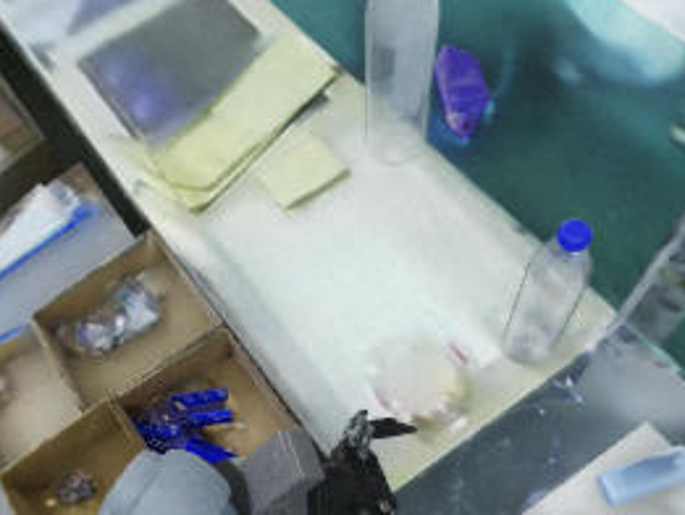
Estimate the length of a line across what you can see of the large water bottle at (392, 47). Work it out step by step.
True span ≈ 8.3 cm
Edges: (364, 47), (435, 47)
Apparent span = 435 - 364 = 71 px
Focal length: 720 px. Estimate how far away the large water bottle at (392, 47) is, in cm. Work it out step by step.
Distance = focal length * true span / apparent span = 720 * 8.3 / 71 = 84.2 cm
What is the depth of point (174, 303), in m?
1.01
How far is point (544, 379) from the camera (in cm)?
84.5
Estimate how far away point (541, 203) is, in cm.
96.1
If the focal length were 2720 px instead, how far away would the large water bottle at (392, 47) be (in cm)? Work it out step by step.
Distance = focal length * true span / apparent span = 2720 * 8.3 / 71 = 318.0 cm
